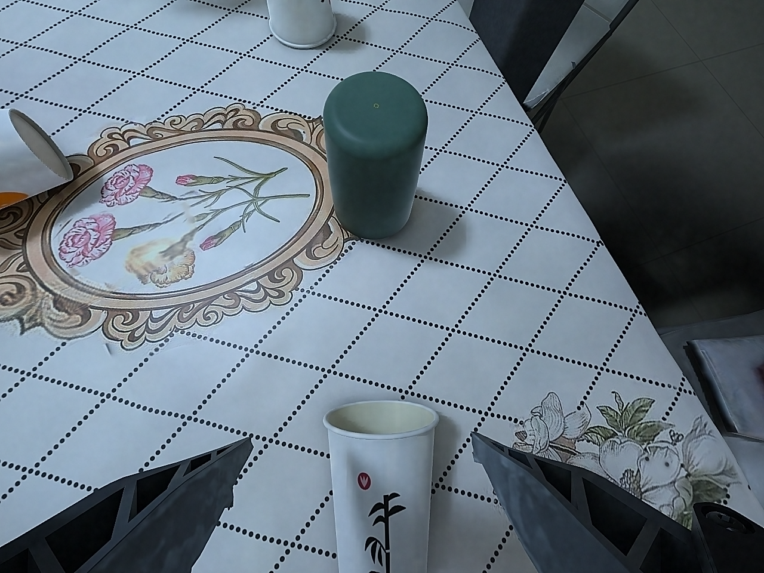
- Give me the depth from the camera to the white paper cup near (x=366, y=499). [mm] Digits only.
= 150
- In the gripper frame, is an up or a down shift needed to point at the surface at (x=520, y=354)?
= up
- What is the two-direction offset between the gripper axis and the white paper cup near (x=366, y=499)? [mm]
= right: 1, then down: 47
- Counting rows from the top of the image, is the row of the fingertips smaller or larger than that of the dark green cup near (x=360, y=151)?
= larger
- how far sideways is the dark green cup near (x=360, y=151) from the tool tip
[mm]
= left: 3
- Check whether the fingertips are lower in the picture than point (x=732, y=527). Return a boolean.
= false
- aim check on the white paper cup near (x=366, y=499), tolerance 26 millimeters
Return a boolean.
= false
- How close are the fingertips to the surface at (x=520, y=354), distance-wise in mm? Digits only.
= 178
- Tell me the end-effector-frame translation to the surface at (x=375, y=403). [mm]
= right: 7, then down: 23, then forward: 111
